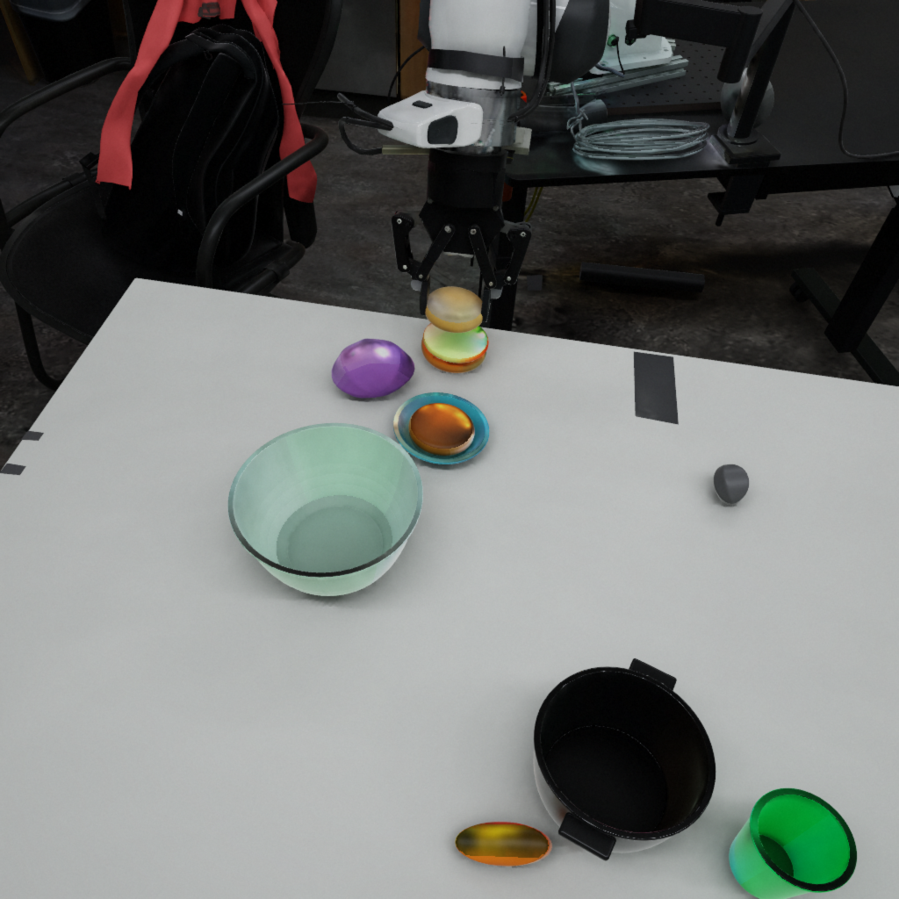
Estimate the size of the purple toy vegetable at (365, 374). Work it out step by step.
Actual span ≈ 7.3 cm
Opposite edges: (347, 393), (396, 345)
Span in the image = √((396 - 347)² + (393 - 345)²) = 69 px
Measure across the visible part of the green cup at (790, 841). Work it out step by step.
Actual span ≈ 8.6 cm
Opposite edges: (729, 851), (851, 832)
Span in the image = √((851 - 729)² + (851 - 832)²) = 123 px
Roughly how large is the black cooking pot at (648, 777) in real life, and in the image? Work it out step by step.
Actual span ≈ 12.3 cm
Opposite edges: (540, 797), (697, 718)
Span in the image = √((697 - 540)² + (797 - 718)²) = 176 px
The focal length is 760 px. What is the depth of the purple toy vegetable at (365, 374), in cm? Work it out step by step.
Distance from the camera = focal length · actual span / span in the image = 760 · 7.3 / 69 = 80.4 cm
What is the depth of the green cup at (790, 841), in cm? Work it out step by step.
Distance from the camera = focal length · actual span / span in the image = 760 · 8.6 / 123 = 53.1 cm
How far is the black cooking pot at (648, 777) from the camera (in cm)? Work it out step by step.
Distance from the camera = focal length · actual span / span in the image = 760 · 12.3 / 176 = 53.1 cm
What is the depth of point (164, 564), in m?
0.683
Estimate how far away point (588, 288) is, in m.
2.242
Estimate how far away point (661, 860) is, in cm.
54.6
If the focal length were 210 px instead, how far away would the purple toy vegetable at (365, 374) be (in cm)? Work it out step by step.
Distance from the camera = focal length · actual span / span in the image = 210 · 7.3 / 69 = 22.2 cm
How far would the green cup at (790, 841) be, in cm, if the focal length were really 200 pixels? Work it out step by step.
Distance from the camera = focal length · actual span / span in the image = 200 · 8.6 / 123 = 14.0 cm
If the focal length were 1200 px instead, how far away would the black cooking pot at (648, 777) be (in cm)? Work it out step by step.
Distance from the camera = focal length · actual span / span in the image = 1200 · 12.3 / 176 = 83.9 cm
